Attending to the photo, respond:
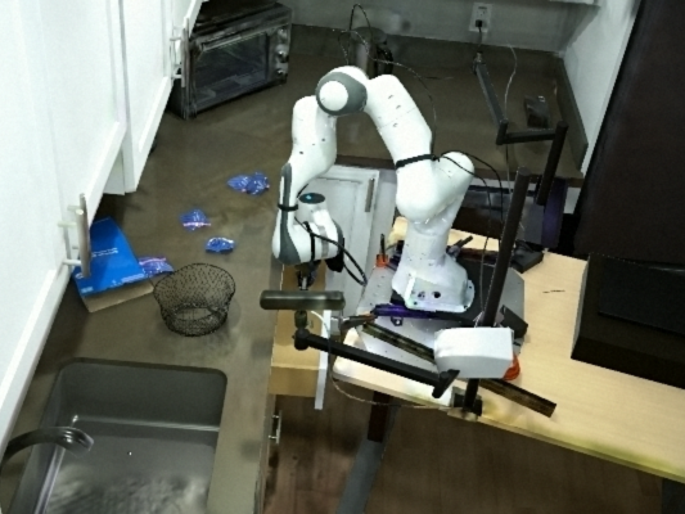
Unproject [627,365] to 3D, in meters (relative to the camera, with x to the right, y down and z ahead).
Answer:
(0.732, 0.279, 2.354)

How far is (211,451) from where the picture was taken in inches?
89.94

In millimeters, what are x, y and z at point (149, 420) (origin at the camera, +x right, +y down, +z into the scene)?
(-482, 410, 2332)

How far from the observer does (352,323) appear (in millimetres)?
2391

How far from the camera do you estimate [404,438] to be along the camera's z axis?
3.247 m

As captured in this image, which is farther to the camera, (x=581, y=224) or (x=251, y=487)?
(x=581, y=224)

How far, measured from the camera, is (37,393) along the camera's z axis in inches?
82.43

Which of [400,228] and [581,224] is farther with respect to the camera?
[581,224]

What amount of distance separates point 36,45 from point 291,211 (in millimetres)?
1102

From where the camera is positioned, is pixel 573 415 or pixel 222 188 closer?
pixel 573 415

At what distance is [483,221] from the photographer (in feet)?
10.264

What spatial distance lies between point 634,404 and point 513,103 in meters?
1.345

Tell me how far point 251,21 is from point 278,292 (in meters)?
1.335

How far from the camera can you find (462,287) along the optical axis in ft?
7.915

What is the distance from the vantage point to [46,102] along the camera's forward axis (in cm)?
133.4

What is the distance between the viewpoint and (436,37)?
3358 millimetres

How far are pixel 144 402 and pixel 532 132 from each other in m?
1.215
